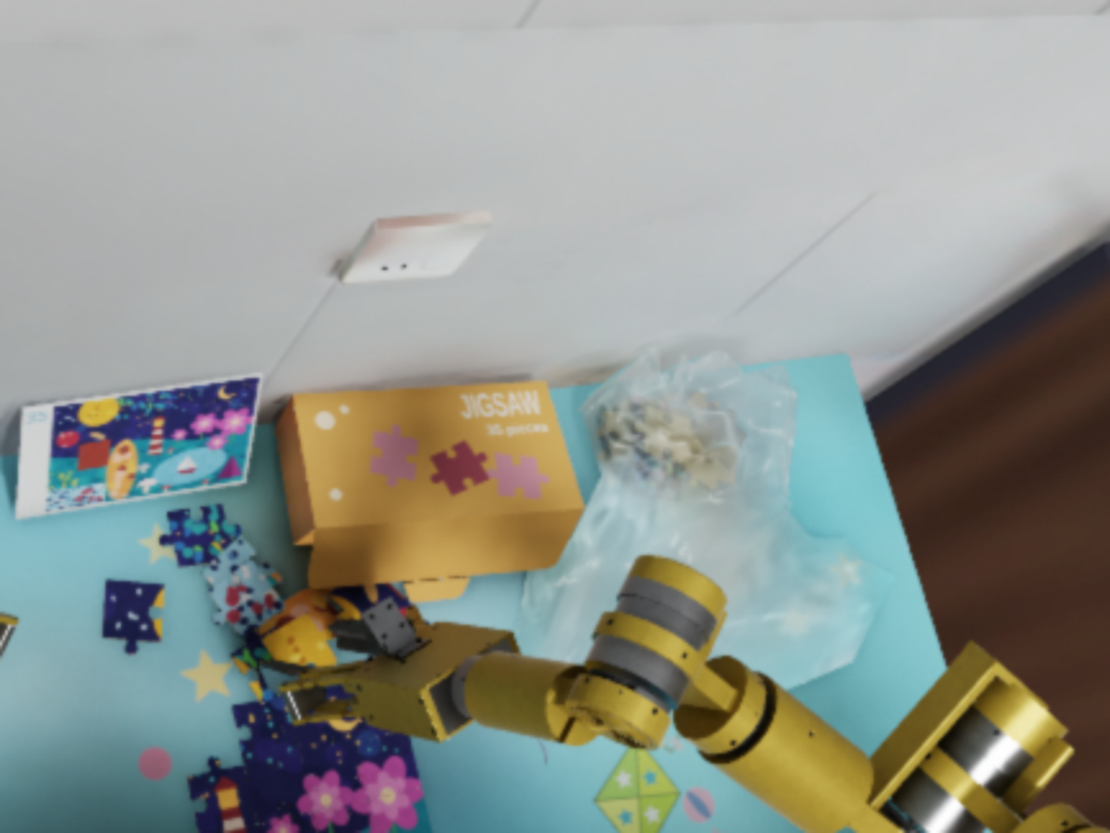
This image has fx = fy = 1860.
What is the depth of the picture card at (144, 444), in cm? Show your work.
Physical span ≈ 17.8 cm
Edge pixels: (18, 463), (254, 429)
Apparent span = √((254 - 18)² + (463 - 429)²) = 238 px
Depth = focal length × physical span / apparent span = 1860 × 17.8 / 238 = 139.1 cm
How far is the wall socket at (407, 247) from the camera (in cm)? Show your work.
Physical span ≈ 8.5 cm
Edge pixels: (352, 252), (479, 241)
Apparent span = √((479 - 352)² + (252 - 241)²) = 127 px
Depth = focal length × physical span / apparent span = 1860 × 8.5 / 127 = 124.5 cm
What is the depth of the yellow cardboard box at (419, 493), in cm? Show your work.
Physical span ≈ 23.6 cm
Edge pixels: (288, 501), (577, 485)
Apparent span = √((577 - 288)² + (501 - 485)²) = 289 px
Depth = focal length × physical span / apparent span = 1860 × 23.6 / 289 = 151.9 cm
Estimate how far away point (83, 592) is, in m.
1.399
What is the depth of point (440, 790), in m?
1.458
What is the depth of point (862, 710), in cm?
163.5
